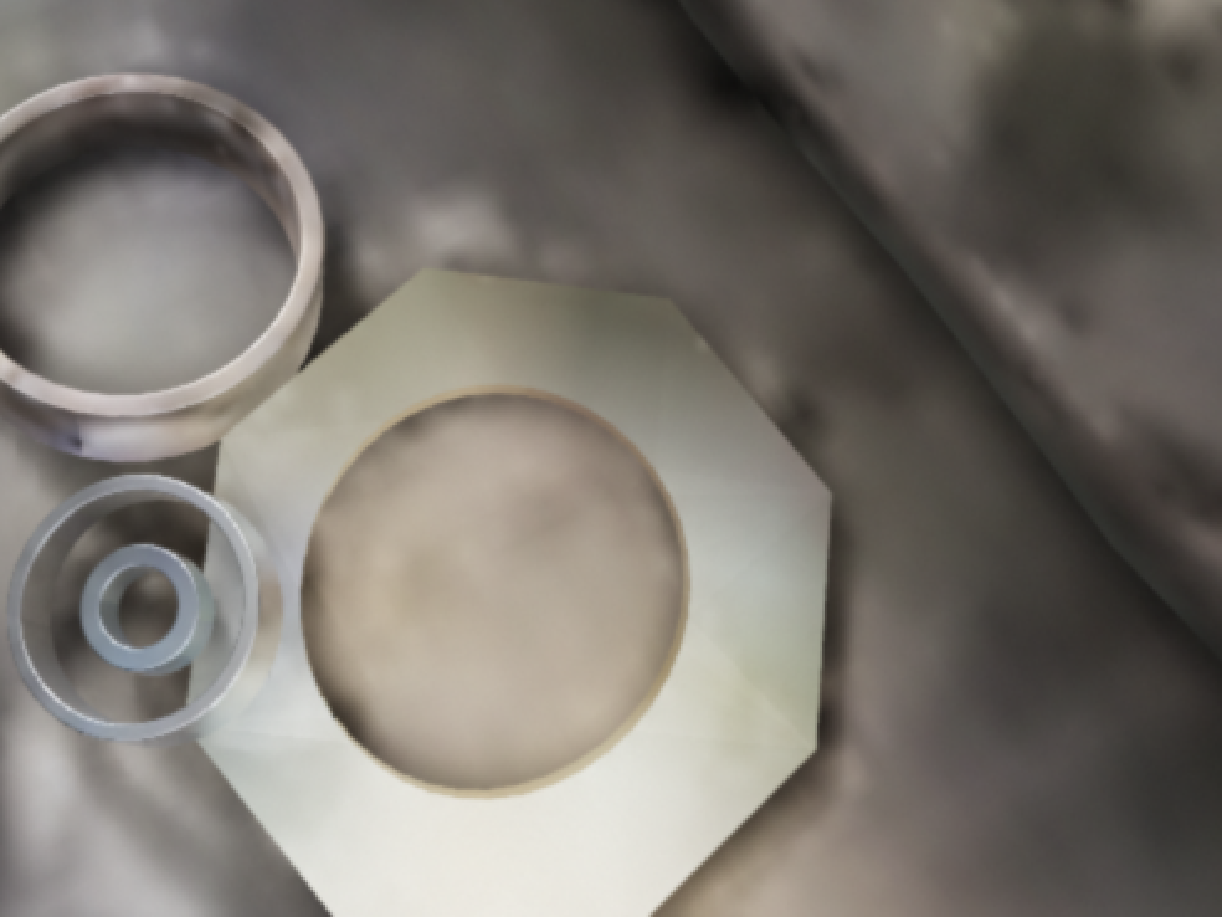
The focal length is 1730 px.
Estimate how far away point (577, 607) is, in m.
0.248
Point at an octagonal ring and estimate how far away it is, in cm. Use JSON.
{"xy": [768, 513], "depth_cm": 25.0}
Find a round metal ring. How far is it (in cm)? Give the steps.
Position in the image: (21, 629)
Edge pixels: (145, 474), (145, 747)
Size in pixels = 747 - 474 = 273 px
True size ~ 3.7 cm
Distance = focal length * true size / size in pixels = 1730 * 3.7 / 273 = 23.4 cm
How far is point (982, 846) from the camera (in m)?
0.244
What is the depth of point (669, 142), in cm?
27.2
